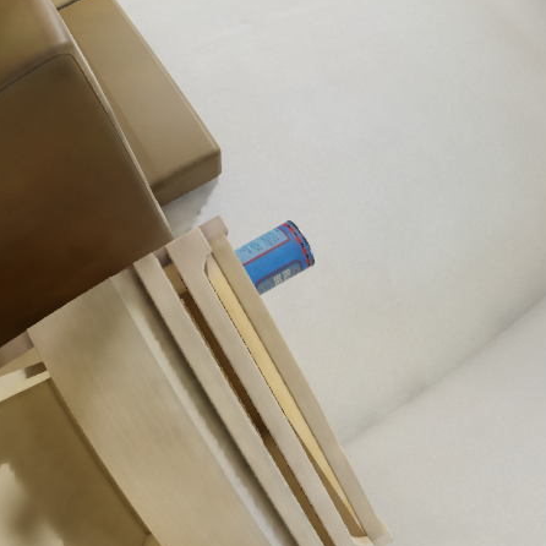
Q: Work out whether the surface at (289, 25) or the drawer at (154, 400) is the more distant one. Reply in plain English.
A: Comparing the drawer at (154, 400) and the surface at (289, 25), the more distant object is the surface at (289, 25).
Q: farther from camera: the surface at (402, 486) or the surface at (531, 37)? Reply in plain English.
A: Of the surface at (402, 486) and the surface at (531, 37), the more remote from the camera is the surface at (531, 37).
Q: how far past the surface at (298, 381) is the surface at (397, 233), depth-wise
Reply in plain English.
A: The additional distance from the camera to the surface at (397, 233), beyond the surface at (298, 381), is 61.2 cm.
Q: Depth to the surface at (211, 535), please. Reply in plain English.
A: From the lens, the surface at (211, 535) is about 33.6 cm away.
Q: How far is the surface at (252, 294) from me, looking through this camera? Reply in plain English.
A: The depth at the surface at (252, 294) is 37.8 cm.
